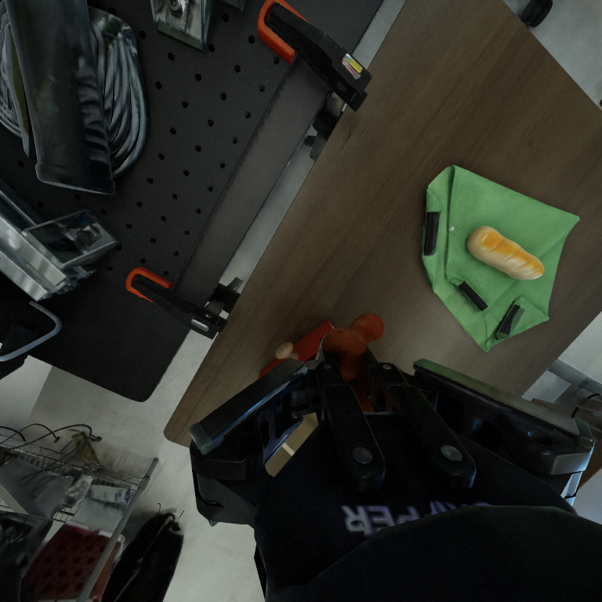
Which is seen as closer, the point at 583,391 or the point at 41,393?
the point at 41,393

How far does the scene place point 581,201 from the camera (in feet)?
0.983

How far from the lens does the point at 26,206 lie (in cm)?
22.9

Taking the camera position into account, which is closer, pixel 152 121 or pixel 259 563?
pixel 259 563

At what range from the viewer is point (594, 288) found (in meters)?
0.336

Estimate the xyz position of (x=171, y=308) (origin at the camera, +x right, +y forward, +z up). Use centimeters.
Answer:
(-12.8, 24.1, -0.7)

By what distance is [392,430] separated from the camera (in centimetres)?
8.6

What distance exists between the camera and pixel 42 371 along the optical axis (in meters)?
1.052

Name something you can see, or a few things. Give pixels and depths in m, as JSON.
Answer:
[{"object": "yellow toy bread", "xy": [479, 243], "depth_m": 0.272}]

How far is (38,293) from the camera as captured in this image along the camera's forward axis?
8.69 inches

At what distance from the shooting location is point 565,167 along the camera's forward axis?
0.287 meters

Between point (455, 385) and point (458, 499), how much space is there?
0.177 feet

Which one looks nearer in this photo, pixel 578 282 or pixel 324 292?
pixel 324 292

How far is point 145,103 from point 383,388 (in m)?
0.294

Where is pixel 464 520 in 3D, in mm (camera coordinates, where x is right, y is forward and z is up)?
(23, 35, -32)

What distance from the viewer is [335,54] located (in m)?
0.194

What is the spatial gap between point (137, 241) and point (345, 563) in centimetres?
29.6

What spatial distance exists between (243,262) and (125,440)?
3.432 ft
